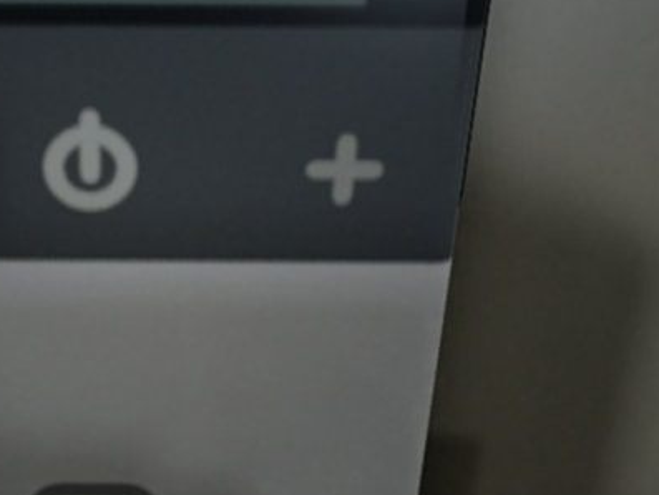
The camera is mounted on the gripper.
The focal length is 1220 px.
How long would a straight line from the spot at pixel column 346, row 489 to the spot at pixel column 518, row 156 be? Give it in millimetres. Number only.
34
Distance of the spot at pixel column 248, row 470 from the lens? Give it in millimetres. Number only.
102
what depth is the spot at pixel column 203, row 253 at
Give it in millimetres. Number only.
92
